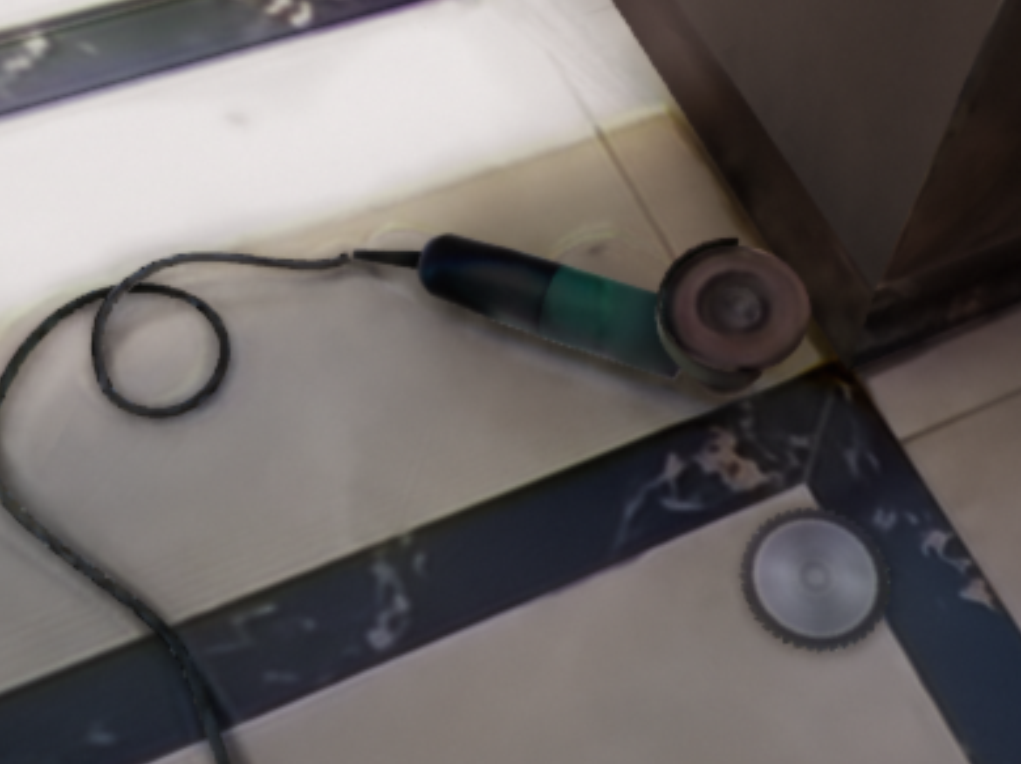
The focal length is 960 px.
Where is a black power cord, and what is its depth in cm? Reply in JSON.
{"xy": [124, 404], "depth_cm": 73.0}
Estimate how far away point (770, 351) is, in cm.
66.7
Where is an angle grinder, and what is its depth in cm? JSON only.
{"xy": [750, 310], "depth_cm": 67.6}
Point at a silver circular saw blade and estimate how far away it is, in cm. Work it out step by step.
Location: (833, 582)
Edge pixels: (782, 514), (848, 644)
Span in pixels = √((848 − 782)² + (644 − 514)²) = 146 px
Real span ≈ 10.5 cm
Depth = focal length × real span / span in pixels = 960 × 10.5 / 146 = 69.0 cm
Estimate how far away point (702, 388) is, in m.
0.751
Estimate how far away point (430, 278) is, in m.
0.753
